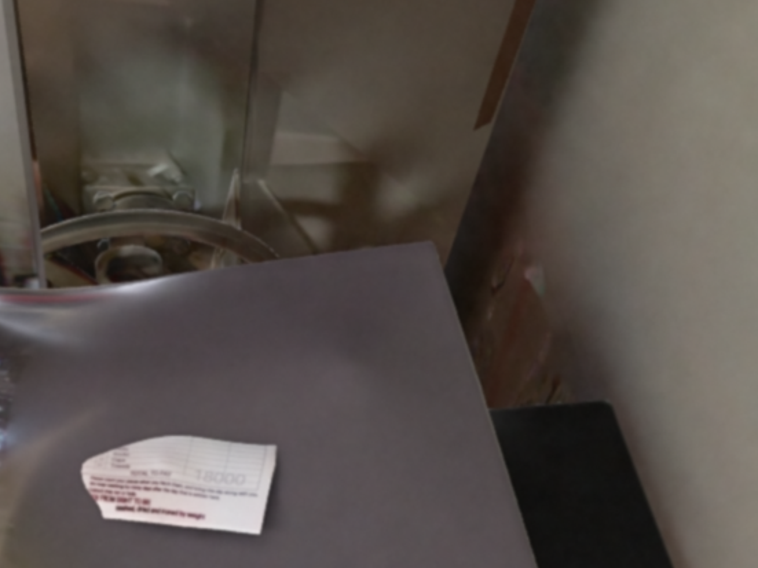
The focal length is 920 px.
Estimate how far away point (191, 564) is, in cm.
49.6
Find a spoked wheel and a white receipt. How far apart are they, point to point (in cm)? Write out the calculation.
Spoked wheel: pixel (182, 222), depth: about 88.9 cm
White receipt: pixel (171, 490), depth: about 49.6 cm
Offset in the image plane: about 19.5 cm
Depth offset = 88.9 - 49.6 = 39.3 cm
Straight-line distance = sqrt(offset in the image plane^2 + depth offset^2) = sqrt(19.5^2 + 39.3^2) = 43.9 cm
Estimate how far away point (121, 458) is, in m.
0.501
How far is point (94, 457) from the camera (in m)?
0.499
